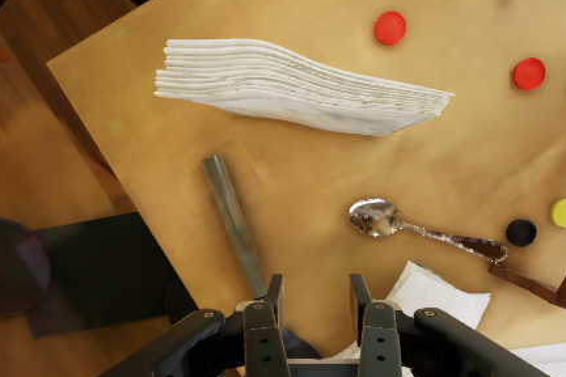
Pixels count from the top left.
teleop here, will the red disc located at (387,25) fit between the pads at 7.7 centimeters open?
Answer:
yes
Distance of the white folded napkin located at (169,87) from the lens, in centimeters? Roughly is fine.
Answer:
From the lens, the white folded napkin located at (169,87) is about 18 centimeters away.
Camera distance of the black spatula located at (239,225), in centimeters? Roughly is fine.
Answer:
The estimated depth of the black spatula located at (239,225) from the camera is 34 centimeters.
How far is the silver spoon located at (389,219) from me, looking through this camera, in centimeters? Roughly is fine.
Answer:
The silver spoon located at (389,219) lies at roughly 36 centimeters from the camera.
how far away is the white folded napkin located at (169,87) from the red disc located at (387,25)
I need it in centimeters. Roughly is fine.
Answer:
The distance separating the red disc located at (387,25) and the white folded napkin located at (169,87) is roughly 24 centimeters.
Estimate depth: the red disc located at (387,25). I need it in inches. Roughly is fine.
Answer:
Looking through the camera, the red disc located at (387,25) is about 13 inches away.
